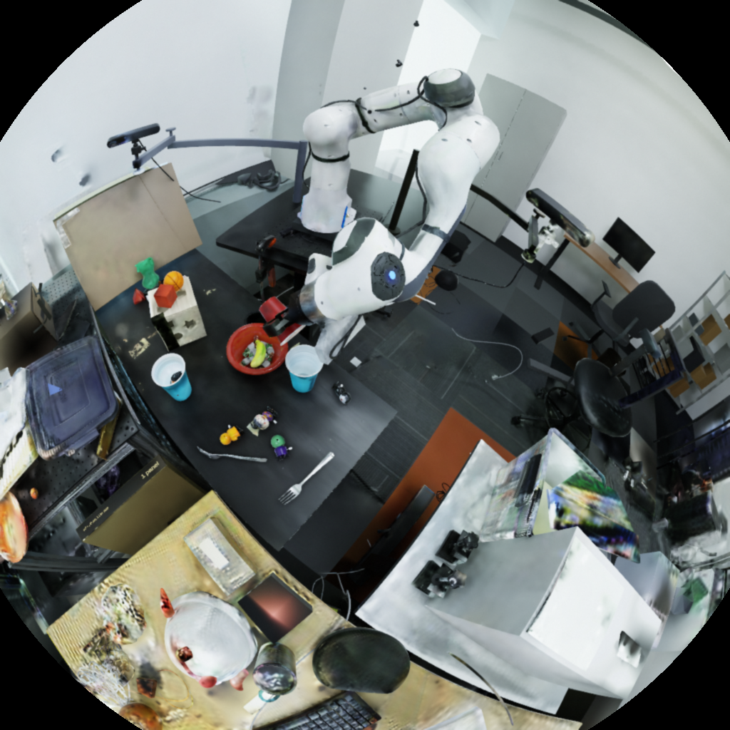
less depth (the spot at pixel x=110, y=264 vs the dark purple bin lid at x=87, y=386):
The dark purple bin lid at x=87, y=386.
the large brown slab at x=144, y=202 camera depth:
76.4 cm.
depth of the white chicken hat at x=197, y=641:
26.4 cm.
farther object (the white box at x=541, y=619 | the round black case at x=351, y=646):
The round black case.
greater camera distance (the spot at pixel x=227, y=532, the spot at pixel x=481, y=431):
The spot at pixel x=481, y=431.
